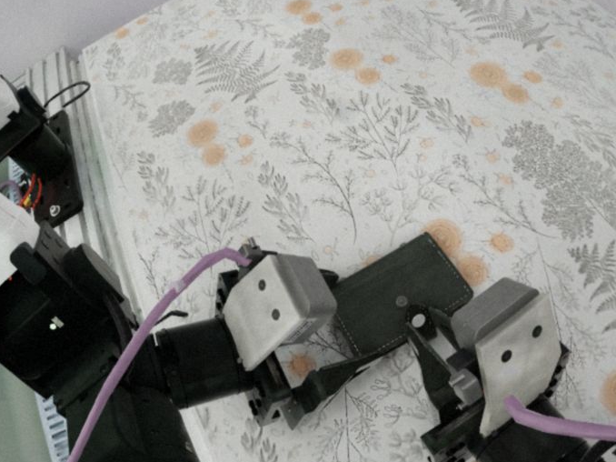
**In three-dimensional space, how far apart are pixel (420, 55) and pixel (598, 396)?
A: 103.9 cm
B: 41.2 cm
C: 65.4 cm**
B

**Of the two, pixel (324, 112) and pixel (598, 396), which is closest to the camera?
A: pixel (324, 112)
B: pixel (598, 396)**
B

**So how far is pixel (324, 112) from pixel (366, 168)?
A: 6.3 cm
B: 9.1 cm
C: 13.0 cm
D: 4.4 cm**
B

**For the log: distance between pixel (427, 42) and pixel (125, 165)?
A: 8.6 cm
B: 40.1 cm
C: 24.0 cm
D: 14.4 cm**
B

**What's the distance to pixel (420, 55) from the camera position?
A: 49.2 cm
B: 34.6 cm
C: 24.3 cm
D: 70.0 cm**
A

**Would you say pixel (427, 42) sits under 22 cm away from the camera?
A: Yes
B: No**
B

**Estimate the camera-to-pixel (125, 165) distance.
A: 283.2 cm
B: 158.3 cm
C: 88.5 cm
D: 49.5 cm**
D

